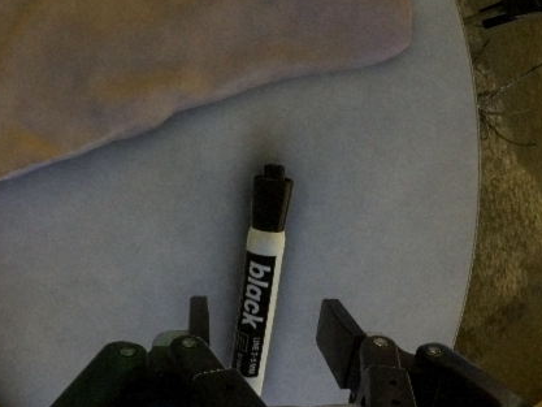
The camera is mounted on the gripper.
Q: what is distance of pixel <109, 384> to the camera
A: ~3.5 inches
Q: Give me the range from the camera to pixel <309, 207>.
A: ~7.9 inches
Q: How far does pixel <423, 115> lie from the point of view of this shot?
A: ~8.0 inches
